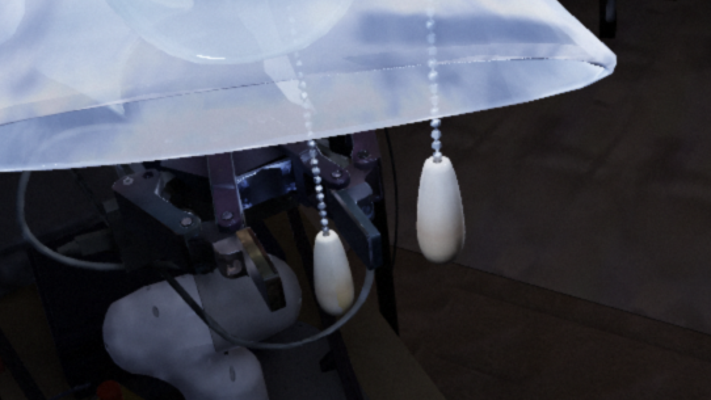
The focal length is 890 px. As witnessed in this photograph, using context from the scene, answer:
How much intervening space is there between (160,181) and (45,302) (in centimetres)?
122.7

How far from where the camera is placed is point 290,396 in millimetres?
1497

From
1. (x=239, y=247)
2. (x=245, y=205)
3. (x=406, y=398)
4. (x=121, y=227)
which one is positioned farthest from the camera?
(x=406, y=398)

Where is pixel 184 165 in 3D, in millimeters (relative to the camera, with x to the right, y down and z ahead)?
(-85, -17, 446)

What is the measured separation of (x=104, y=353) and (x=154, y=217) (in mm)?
1175

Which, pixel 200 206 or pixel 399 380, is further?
pixel 399 380

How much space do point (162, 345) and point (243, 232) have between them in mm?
735

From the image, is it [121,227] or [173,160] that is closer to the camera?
[173,160]

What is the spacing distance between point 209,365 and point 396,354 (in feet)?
1.57

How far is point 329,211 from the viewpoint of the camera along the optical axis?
436 millimetres

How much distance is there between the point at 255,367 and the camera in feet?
4.01

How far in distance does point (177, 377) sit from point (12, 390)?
1.995ft

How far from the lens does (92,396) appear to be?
155.6cm

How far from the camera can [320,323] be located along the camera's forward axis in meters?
1.64

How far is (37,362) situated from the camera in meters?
1.64

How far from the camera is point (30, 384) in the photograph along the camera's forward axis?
154.6cm

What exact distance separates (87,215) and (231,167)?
1.46m

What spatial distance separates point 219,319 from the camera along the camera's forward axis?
1.11 metres

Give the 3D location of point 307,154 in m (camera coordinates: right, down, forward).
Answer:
(-0.023, -0.022, 0.432)

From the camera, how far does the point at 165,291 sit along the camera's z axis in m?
1.11

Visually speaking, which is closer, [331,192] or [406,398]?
[331,192]

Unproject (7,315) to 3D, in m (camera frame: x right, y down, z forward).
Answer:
(-0.681, 0.226, 1.744)

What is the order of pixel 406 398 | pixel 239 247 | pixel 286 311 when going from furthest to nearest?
pixel 406 398 > pixel 286 311 > pixel 239 247
